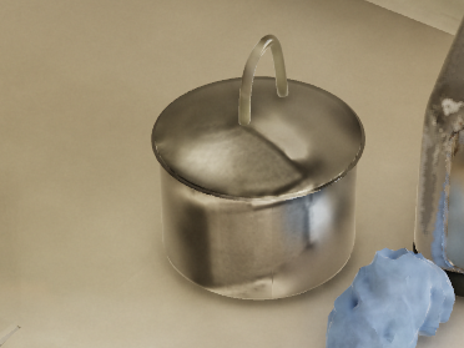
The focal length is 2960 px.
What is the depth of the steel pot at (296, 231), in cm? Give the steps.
Real span ≈ 16.1 cm
Edge pixels: (161, 197), (356, 200)
Span in pixels = √((356 - 161)² + (200 - 197)²) = 195 px
Distance = focal length × real span / span in pixels = 2960 × 16.1 / 195 = 244.4 cm
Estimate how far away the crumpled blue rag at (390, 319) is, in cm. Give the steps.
Real span ≈ 7.0 cm
Edge pixels: (351, 283), (416, 342)
Span in pixels = √((416 - 351)² + (342 - 283)²) = 88 px
Distance = focal length × real span / span in pixels = 2960 × 7.0 / 88 = 235.5 cm
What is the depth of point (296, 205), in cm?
237.7
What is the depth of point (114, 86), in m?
2.697
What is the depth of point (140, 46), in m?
2.749
